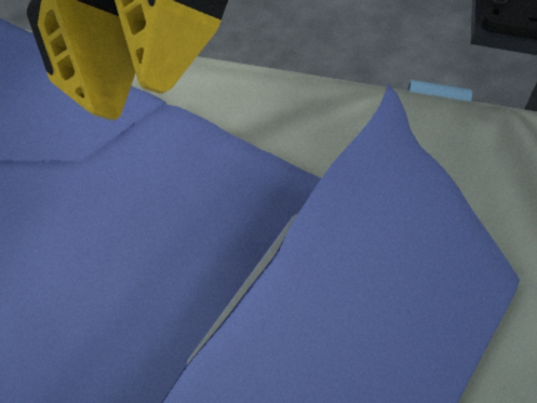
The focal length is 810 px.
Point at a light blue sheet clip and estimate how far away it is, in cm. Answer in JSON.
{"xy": [467, 96], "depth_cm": 66.6}
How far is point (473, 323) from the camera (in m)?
0.495
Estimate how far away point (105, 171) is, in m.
0.592
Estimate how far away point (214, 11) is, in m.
0.352
